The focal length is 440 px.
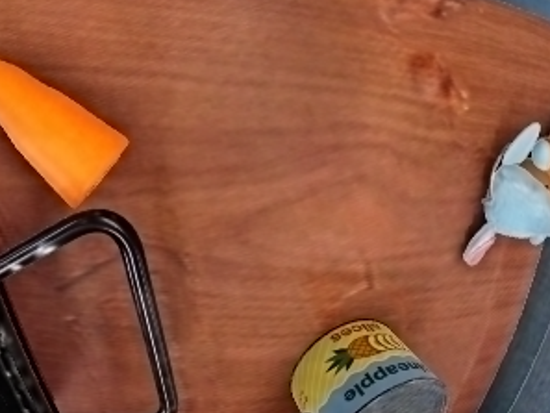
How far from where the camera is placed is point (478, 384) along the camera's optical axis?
293 millimetres

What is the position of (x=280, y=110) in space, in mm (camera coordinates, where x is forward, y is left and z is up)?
(177, -3, 39)

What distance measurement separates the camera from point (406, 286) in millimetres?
231

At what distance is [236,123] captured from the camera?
17.2cm

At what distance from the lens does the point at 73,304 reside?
17.3 centimetres

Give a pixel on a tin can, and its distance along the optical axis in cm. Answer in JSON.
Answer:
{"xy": [384, 400], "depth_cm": 17.7}

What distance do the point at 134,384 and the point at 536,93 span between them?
270 mm

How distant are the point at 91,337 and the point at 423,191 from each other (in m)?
0.172

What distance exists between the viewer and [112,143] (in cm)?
13.5

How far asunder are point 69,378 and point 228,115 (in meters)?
0.143

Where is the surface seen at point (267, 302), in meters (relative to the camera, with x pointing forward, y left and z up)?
(0.203, 0.002, -0.045)

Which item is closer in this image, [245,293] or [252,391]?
[245,293]

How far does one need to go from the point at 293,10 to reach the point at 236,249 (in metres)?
0.102

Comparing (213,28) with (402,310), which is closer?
(213,28)

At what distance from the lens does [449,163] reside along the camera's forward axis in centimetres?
21.7

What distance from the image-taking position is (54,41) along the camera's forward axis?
0.455 feet

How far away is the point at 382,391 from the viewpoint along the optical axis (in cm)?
17.6
